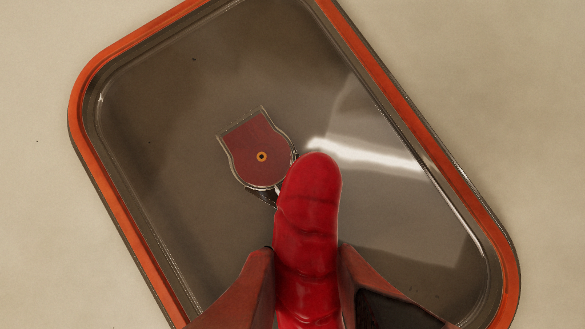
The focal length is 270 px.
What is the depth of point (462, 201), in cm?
12.3
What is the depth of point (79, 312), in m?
0.135
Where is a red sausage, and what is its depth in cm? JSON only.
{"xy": [301, 262], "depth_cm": 10.5}
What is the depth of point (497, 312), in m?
0.117
